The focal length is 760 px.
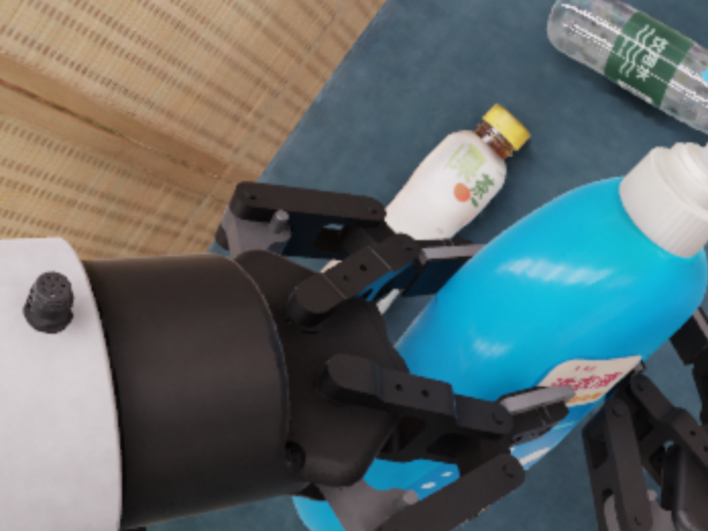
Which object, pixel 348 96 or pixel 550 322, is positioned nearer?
pixel 550 322

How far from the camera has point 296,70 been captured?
3.683 ft

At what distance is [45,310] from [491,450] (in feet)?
0.486

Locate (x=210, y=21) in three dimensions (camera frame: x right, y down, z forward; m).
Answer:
(-0.180, -0.308, 0.917)

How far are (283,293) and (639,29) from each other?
46.0cm

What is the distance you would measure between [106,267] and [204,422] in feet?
0.156

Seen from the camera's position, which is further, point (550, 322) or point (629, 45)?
point (629, 45)

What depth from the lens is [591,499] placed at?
60.0 centimetres

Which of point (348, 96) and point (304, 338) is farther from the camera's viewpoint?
point (348, 96)

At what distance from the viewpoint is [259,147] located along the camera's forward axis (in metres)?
1.175

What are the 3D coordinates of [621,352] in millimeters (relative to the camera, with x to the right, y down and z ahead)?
(96, 32, 261)

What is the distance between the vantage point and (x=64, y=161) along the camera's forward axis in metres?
0.869

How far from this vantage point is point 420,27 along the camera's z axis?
706mm

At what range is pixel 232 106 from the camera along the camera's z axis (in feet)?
3.482

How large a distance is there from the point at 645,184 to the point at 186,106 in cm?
83.0

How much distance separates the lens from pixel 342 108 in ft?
2.378

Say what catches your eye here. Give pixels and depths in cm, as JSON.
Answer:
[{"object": "white bottle", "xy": [448, 204], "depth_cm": 61.6}, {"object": "clear bottle", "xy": [574, 23], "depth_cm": 58.9}]

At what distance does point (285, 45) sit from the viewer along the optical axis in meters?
1.066
